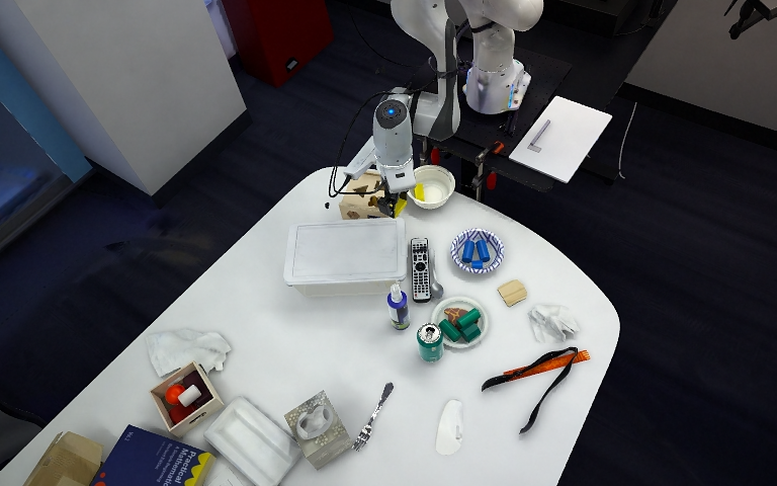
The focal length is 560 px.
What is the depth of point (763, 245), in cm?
238.5
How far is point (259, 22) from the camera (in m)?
2.923
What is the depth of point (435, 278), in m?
1.578
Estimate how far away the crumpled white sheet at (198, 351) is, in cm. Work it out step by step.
Actual size ≈ 22.6 cm
Edge pixels: (148, 353), (227, 351)
Apparent size = √((227 − 148)² + (353 − 351)²) = 79 px
Depth = focal length × actual size / apparent size = 560 × 22.6 / 79 = 160.2 cm
